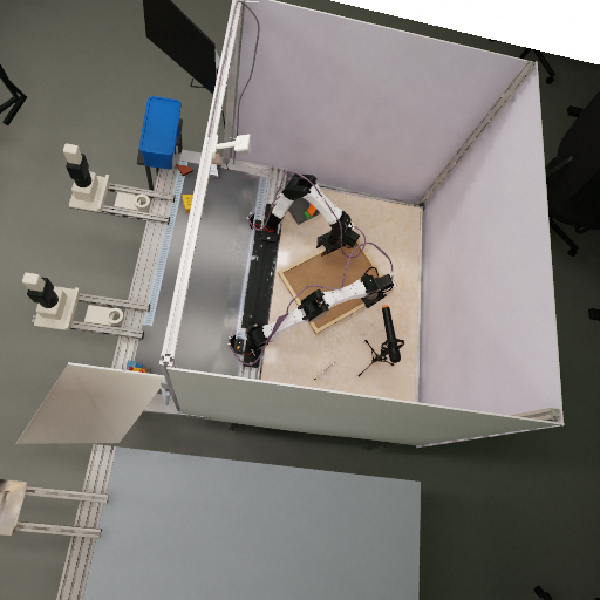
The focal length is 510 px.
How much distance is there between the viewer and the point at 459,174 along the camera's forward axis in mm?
2306

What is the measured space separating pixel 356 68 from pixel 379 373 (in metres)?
1.269

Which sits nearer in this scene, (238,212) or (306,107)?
(306,107)

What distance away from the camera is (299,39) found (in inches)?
71.13

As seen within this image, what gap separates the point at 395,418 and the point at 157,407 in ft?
3.300

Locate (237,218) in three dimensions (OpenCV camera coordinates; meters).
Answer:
(-0.299, -0.388, 2.415)

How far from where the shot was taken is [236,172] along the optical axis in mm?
2496

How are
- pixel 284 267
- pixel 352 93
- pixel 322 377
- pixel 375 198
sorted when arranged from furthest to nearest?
1. pixel 375 198
2. pixel 284 267
3. pixel 322 377
4. pixel 352 93

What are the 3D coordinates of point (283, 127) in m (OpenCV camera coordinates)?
(-0.076, -0.770, 2.257)

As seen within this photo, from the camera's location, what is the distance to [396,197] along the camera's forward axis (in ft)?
8.801

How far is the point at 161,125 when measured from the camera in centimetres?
235.9

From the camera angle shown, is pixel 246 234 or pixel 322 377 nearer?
pixel 322 377

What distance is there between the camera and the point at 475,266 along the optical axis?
2.006 m

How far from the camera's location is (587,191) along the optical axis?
10.623ft

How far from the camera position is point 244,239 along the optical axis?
93.91 inches

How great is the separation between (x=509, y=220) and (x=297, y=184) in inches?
32.31

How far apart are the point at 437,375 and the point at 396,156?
1.022m

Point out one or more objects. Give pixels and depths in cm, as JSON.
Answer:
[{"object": "black tripod stand", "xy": [383, 348], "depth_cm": 207.1}, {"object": "blue tub", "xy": [156, 124], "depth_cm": 235.7}]
